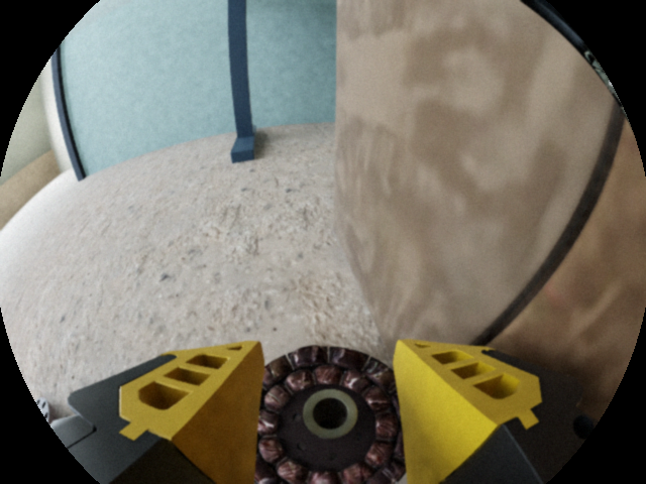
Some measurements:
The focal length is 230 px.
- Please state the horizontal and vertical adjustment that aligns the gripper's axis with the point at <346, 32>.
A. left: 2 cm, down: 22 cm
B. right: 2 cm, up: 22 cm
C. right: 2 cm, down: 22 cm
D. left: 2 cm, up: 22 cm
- B
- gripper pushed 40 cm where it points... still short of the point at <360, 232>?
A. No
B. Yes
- A
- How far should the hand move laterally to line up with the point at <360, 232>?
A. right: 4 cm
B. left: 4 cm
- A
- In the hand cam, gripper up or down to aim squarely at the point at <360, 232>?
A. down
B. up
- B
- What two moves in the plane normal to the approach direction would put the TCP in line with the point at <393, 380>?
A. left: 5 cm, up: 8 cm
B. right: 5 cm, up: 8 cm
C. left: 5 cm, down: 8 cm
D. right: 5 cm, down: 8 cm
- D
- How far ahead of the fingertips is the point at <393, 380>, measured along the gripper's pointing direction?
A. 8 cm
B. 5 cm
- B
